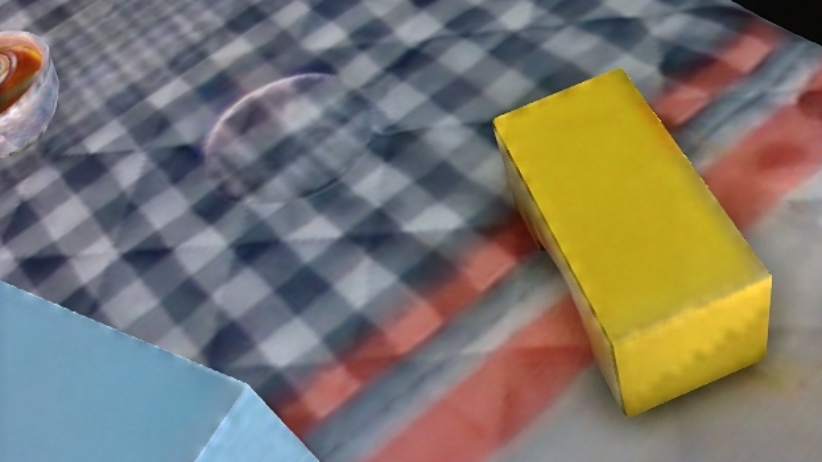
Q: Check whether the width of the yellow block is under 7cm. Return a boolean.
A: True
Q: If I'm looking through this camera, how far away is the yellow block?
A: Estimated at 14.8cm.
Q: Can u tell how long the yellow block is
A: I'd guess 6.4cm.
